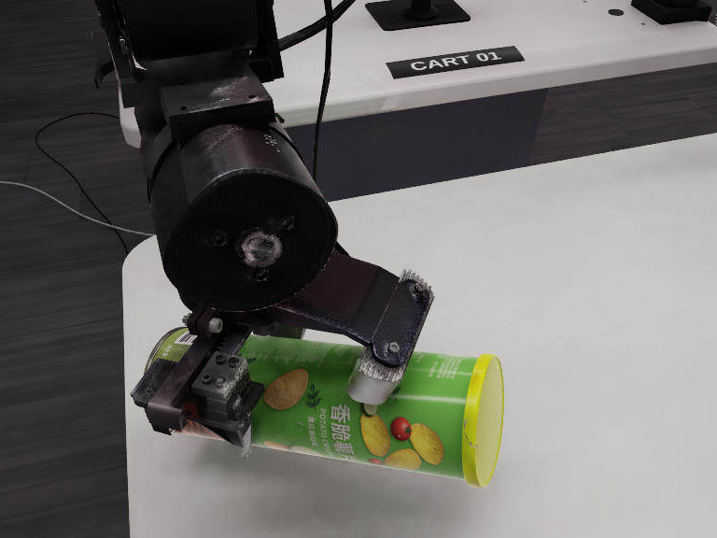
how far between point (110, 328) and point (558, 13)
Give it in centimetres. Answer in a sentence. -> The estimated distance from point (558, 13) to point (110, 328) is 111.0 centimeters.
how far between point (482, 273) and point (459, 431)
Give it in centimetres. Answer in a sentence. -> The estimated distance from point (459, 431) to point (482, 273) is 27.2 centimeters.
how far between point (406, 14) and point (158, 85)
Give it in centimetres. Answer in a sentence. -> The estimated distance from point (158, 85) to point (406, 14) is 58.8 centimeters.
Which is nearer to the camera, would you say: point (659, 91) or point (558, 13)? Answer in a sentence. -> Between point (659, 91) and point (558, 13), the one more in the foreground is point (558, 13).
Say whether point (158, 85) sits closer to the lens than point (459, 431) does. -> Yes.
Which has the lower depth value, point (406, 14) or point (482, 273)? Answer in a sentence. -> Between point (482, 273) and point (406, 14), the nearer to the camera turns out to be point (482, 273).
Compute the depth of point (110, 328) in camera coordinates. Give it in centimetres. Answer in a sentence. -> Looking through the camera, point (110, 328) is about 147.7 centimeters away.
